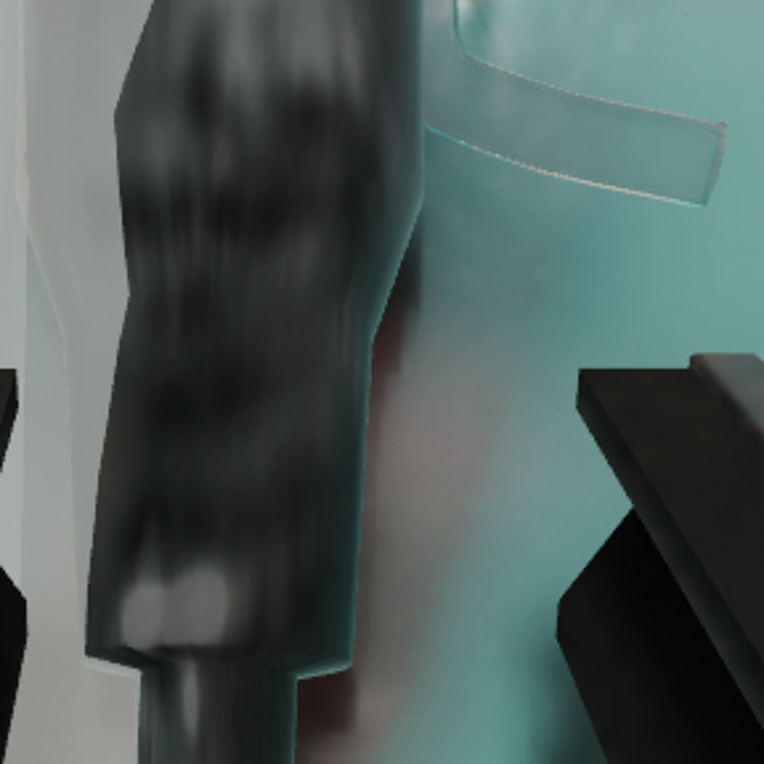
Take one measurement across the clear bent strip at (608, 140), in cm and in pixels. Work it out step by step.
Physical size ≈ 2.7 cm
Opposite edges: (422, 55), (713, 189)
Apparent size = sqrt((713 - 422)^2 + (189 - 55)^2) = 320 px
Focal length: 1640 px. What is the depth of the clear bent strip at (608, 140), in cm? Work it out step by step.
Depth = focal length * physical size / apparent size = 1640 * 2.7 / 320 = 13.8 cm
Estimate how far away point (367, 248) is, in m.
0.131
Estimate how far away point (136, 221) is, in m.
0.127
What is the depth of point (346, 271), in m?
0.129
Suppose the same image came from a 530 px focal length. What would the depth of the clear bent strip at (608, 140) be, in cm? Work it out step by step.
Depth = focal length * physical size / apparent size = 530 * 2.7 / 320 = 4.5 cm
